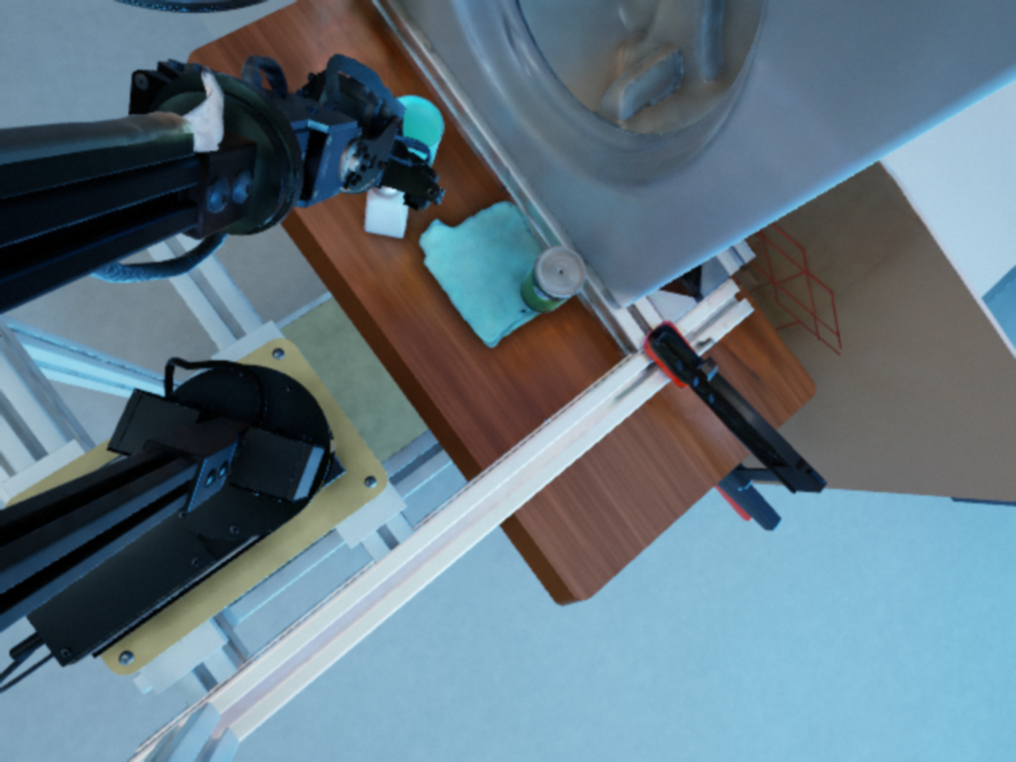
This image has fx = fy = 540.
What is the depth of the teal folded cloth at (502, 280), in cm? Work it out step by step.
Actual size ≈ 11.0 cm
Edge pixels: (462, 223), (530, 320)
Size in pixels = √((530 − 462)² + (320 − 223)²) = 118 px
Depth = focal length × actual size / size in pixels = 540 × 11.0 / 118 = 50.3 cm
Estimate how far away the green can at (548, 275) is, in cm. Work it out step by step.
Actual size ≈ 4.1 cm
Edge pixels: (535, 262), (569, 297)
Size in pixels = √((569 − 535)² + (297 − 262)²) = 49 px
Depth = focal length × actual size / size in pixels = 540 × 4.1 / 49 = 45.2 cm
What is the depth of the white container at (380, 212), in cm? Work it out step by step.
Actual size ≈ 3.4 cm
Edge pixels: (365, 211), (406, 215)
Size in pixels = √((406 − 365)² + (215 − 211)²) = 41 px
Depth = focal length × actual size / size in pixels = 540 × 3.4 / 41 = 44.8 cm
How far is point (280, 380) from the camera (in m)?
0.322
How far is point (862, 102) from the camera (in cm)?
22.9
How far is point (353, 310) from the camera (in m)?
0.491
